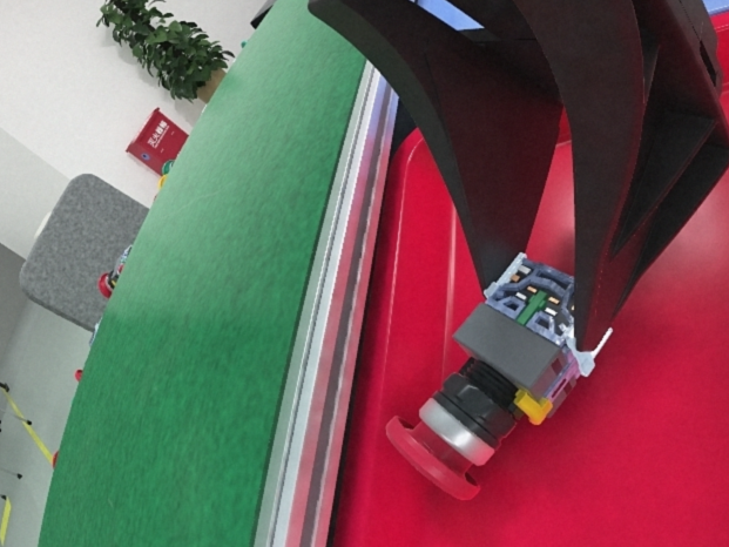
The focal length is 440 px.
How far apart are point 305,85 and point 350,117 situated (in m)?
0.087

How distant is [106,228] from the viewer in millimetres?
1005

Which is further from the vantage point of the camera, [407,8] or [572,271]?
[572,271]

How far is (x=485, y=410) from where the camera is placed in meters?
0.127

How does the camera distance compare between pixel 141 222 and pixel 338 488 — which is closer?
pixel 338 488

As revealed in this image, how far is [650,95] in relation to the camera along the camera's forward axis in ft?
0.285

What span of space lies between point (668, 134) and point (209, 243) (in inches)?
9.17

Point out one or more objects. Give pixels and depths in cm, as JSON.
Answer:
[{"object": "red button switch", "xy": [460, 431], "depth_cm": 12.7}]

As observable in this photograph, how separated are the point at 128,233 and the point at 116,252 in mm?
64

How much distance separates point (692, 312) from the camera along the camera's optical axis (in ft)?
0.419

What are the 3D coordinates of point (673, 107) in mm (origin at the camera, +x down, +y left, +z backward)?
(-43, -81, -90)

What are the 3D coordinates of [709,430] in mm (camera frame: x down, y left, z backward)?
(53, -112, -106)

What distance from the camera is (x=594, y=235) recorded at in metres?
0.093

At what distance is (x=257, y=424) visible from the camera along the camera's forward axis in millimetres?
148

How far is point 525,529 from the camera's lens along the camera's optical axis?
0.427ft

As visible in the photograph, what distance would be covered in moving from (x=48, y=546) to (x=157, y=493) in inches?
6.88

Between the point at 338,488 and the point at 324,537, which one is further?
the point at 338,488

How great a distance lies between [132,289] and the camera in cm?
30.6
